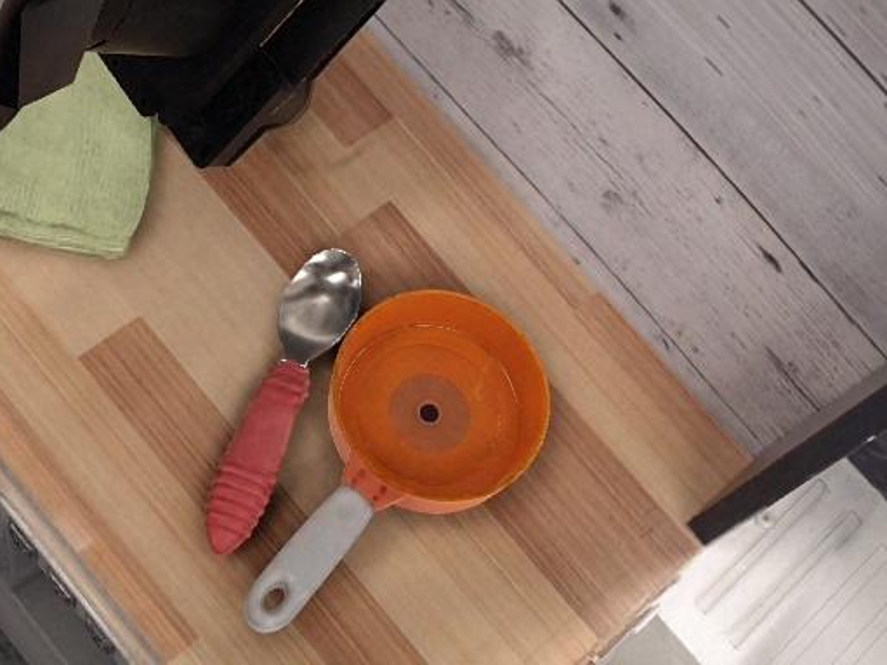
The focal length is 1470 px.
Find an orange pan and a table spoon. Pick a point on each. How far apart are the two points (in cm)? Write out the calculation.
Orange pan: pixel (452, 421), depth ≈ 60.7 cm
Table spoon: pixel (240, 471), depth ≈ 56.3 cm
Difference across the image ≈ 8.2 cm
Depth difference = 60.7 − 56.3 = 4.4 cm
Distance = √(difference across the image² + depth difference²) = √(8.2² + 4.4²) = 9.3 cm
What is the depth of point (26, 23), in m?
0.379
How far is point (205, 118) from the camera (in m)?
0.556
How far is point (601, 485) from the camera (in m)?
0.617
